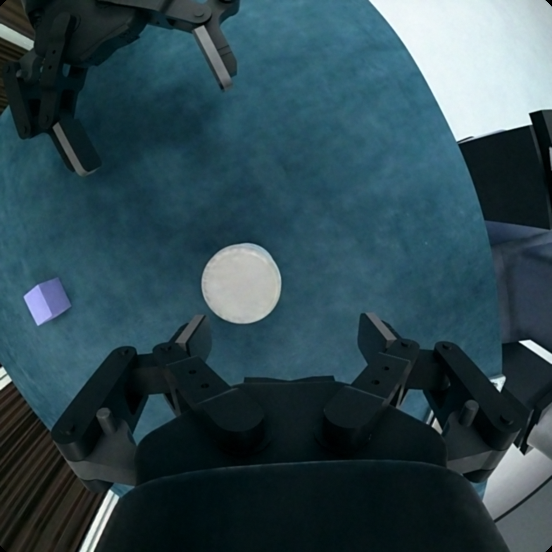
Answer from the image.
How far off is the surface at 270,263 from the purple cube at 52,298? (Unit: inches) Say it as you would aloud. nine inches
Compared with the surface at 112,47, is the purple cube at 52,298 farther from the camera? yes
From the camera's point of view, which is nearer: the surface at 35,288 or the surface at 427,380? the surface at 427,380
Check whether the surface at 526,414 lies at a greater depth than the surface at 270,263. yes
